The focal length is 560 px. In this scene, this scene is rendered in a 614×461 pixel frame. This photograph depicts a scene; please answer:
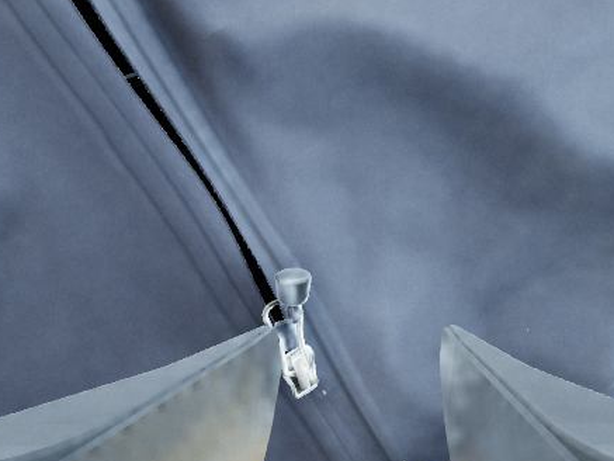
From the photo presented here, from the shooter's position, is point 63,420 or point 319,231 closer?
point 63,420

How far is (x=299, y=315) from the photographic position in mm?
151

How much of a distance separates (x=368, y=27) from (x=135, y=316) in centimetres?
10.4

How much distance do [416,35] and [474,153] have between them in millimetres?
39

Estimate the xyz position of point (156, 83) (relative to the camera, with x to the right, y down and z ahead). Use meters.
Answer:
(-0.040, -0.040, 0.154)

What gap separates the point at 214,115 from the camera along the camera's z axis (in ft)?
0.52

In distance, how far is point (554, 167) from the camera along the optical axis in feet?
0.49

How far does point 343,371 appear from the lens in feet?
0.56

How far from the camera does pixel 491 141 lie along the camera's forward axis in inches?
6.03

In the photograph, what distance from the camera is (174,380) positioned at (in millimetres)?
68

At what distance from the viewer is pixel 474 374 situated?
7.4 centimetres

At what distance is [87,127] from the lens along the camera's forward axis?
15.7cm

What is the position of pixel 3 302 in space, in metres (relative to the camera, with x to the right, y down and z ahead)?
(-0.082, 0.019, 0.172)

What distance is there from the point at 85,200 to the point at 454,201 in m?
0.10

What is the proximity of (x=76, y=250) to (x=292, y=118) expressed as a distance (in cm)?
7.0

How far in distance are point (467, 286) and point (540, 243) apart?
27 millimetres

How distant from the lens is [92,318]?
173 millimetres

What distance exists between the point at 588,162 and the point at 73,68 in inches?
5.45

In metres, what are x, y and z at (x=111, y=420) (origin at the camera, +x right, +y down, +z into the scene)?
(-0.016, 0.016, 0.054)

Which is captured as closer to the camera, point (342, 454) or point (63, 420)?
point (63, 420)
